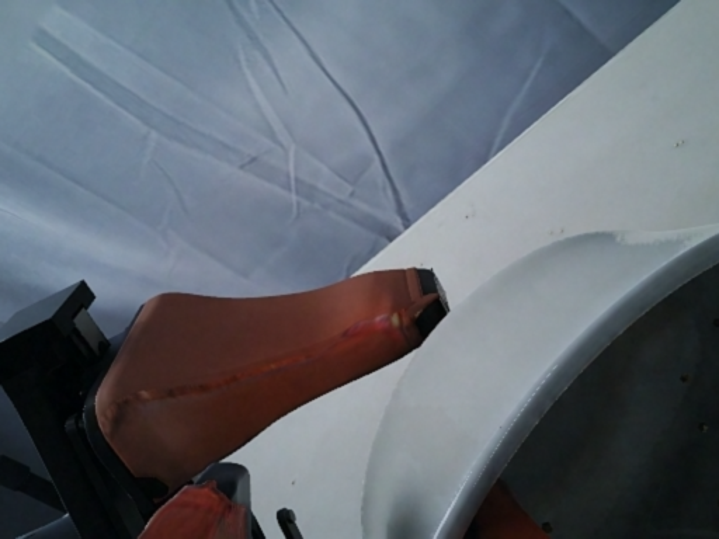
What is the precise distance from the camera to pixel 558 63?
590 mm

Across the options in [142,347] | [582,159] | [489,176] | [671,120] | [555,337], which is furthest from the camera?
[489,176]

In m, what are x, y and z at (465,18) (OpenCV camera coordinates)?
(0.083, -0.197, 0.568)

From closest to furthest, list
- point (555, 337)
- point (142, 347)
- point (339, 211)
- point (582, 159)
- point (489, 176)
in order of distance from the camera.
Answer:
1. point (555, 337)
2. point (142, 347)
3. point (582, 159)
4. point (489, 176)
5. point (339, 211)

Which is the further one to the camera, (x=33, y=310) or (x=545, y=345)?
(x=33, y=310)

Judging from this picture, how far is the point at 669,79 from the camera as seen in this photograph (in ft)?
1.301

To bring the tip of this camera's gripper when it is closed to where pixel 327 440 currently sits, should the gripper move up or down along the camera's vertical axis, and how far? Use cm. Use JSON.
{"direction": "down", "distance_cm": 7.0}

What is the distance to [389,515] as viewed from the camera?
116 millimetres

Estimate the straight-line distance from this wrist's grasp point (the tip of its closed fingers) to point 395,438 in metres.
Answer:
0.014

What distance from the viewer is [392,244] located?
0.551m

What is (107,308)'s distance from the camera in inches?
31.55

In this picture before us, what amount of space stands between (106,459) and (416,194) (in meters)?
0.568

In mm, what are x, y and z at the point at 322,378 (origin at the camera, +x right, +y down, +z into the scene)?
(-8, 22, 147)

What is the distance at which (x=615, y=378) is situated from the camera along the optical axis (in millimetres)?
175

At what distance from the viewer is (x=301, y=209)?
701mm

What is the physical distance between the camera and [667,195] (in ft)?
1.136

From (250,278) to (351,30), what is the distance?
0.284 metres

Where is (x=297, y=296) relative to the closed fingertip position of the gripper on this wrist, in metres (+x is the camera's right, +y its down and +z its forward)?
(-0.012, -0.033, 0.050)

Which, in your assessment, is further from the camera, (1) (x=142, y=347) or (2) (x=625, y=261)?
(1) (x=142, y=347)

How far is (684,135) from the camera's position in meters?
0.361

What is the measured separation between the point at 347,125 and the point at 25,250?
38.0 cm

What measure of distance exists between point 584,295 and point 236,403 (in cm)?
7.4

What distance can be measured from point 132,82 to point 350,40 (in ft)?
0.627

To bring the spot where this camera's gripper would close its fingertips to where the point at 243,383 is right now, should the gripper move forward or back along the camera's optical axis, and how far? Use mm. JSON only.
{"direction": "forward", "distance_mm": 25}

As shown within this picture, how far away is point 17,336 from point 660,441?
0.152 m

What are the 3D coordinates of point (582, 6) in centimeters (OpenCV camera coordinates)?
(17.1, -20.2, 55.7)

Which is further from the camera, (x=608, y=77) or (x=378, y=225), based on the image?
(x=378, y=225)
